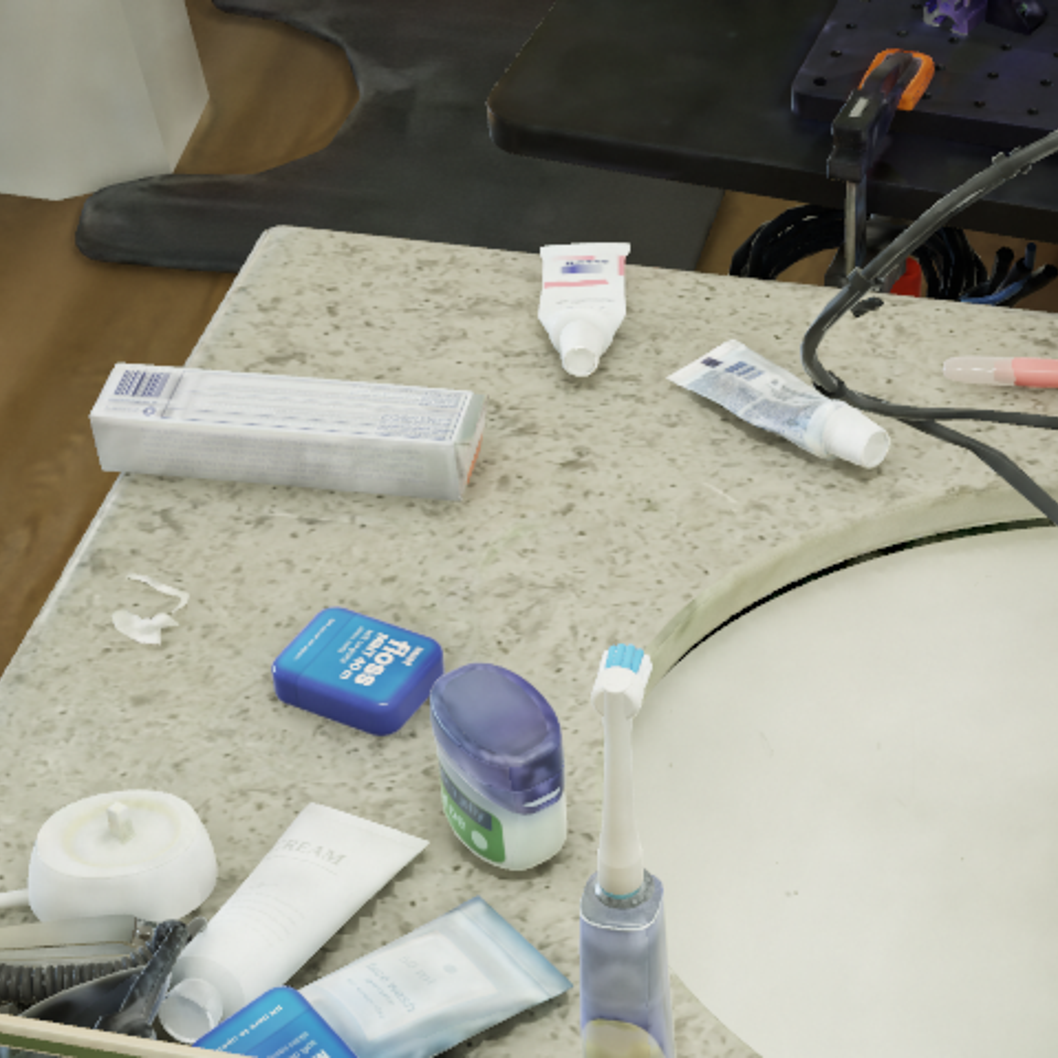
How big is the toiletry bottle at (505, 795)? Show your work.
Real size ≈ 6.9 cm
Edge pixels: (487, 663), (516, 870)
Size in the image = √((516 − 487)² + (870 − 663)²) = 209 px
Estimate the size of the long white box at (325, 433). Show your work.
Real size ≈ 15.2 cm
Edge pixels: (90, 413), (480, 447)
Size in the image = √((480 − 90)² + (447 − 413)²) = 391 px
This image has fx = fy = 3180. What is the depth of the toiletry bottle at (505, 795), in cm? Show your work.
Depth = focal length × real size / size in the image = 3180 × 6.9 / 209 = 105.0 cm
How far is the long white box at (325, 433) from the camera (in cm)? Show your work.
Depth = focal length × real size / size in the image = 3180 × 15.2 / 391 = 123.6 cm
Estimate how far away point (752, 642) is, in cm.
120.1
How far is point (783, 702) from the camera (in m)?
1.210
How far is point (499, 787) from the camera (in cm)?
102.6
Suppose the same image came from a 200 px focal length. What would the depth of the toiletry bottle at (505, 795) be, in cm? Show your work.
Depth = focal length × real size / size in the image = 200 × 6.9 / 209 = 6.6 cm
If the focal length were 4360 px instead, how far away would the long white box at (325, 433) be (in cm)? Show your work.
Depth = focal length × real size / size in the image = 4360 × 15.2 / 391 = 169.5 cm
